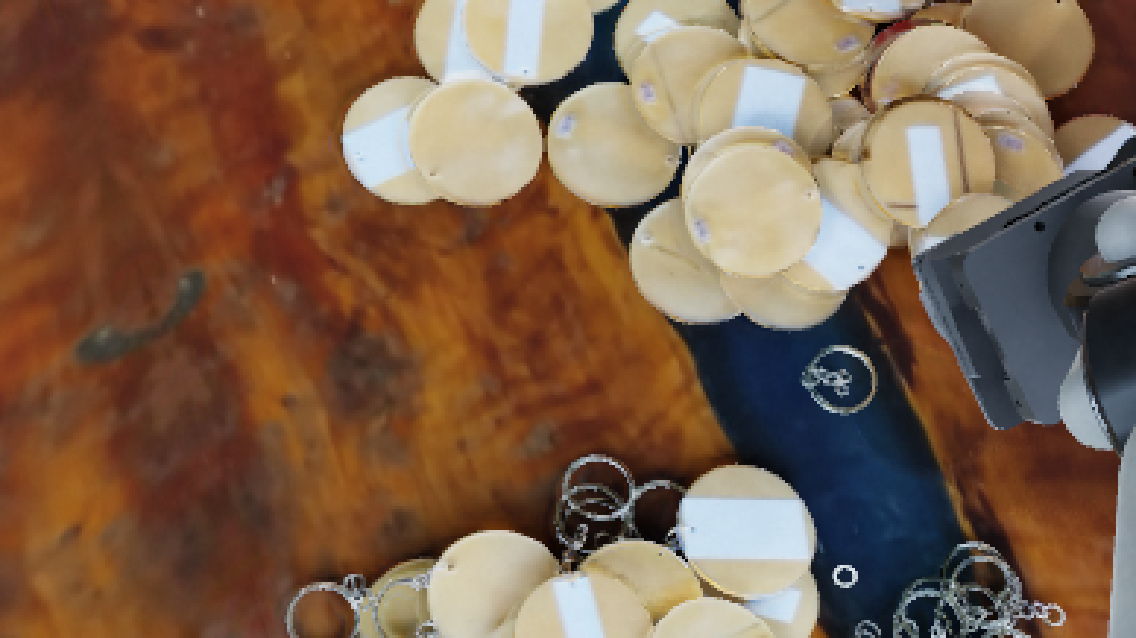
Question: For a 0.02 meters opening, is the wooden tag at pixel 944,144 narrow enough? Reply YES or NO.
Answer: NO.

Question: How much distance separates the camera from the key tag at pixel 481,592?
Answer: 1.39 meters.

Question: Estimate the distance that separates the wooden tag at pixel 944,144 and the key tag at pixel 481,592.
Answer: 0.25 meters.

